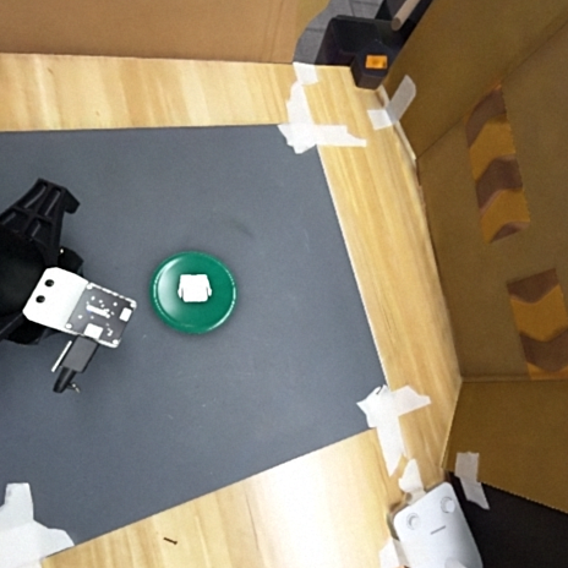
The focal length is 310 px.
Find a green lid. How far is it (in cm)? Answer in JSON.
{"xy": [167, 300], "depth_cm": 31.5}
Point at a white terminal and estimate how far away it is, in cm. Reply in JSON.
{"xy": [197, 293], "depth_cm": 31.3}
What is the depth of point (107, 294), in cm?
20.9
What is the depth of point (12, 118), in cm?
31.1
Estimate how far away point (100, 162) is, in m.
0.326
